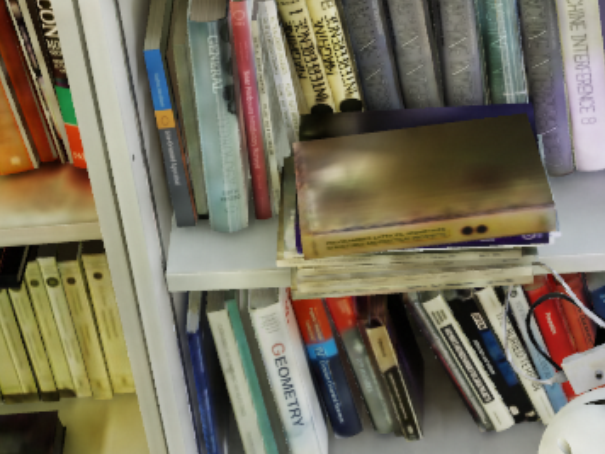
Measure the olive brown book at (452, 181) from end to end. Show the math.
Actual size ≈ 23.5 cm
Edges: (297, 200), (545, 171)
Size in the image = √((545 − 297)² + (200 − 171)²) = 250 px
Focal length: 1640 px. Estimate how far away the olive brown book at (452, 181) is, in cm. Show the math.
Depth = focal length × actual size / size in the image = 1640 × 23.5 / 250 = 154.2 cm
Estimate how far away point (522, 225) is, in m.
1.514
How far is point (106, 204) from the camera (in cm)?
161.8
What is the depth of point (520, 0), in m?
1.644
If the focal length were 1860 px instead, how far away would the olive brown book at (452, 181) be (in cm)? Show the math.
Depth = focal length × actual size / size in the image = 1860 × 23.5 / 250 = 174.8 cm
